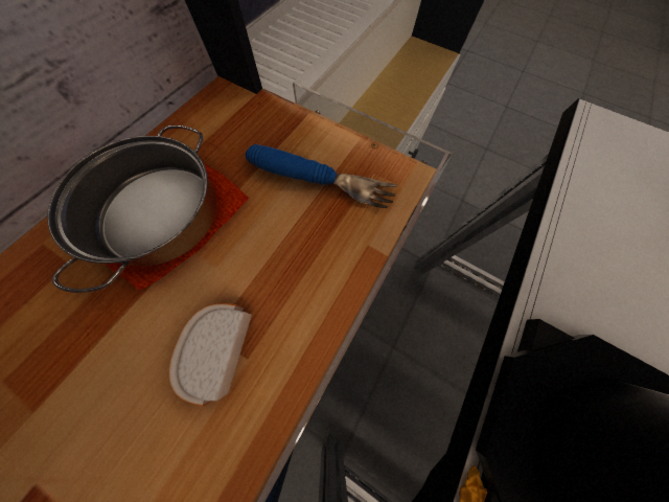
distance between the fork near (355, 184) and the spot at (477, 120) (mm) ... 1153
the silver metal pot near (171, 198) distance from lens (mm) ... 186
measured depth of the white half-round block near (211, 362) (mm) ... 134
